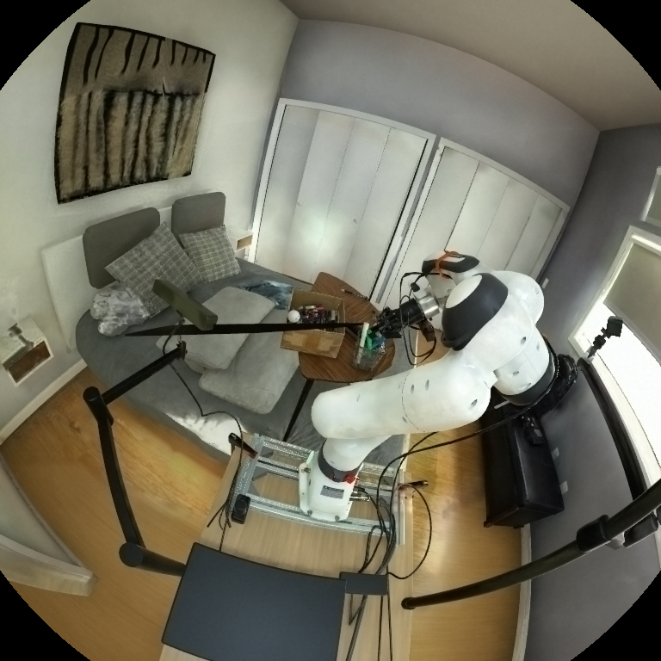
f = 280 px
In three-dimensional space, how far apart are pixel (463, 427) and the cushion near (206, 251)? In meters, please. 2.53 m
Tell me the distance from the viewpoint to the mesh container near (364, 366). In meters, please. 0.98 m
Which one is deeper in the image, the cushion near (206, 251) or pixel (224, 398)? the cushion near (206, 251)
Does the camera see pixel (463, 427) from a shorter distance than pixel (67, 430)? True or false? false
the depth at pixel (483, 572)? In meters, please. 1.11 m
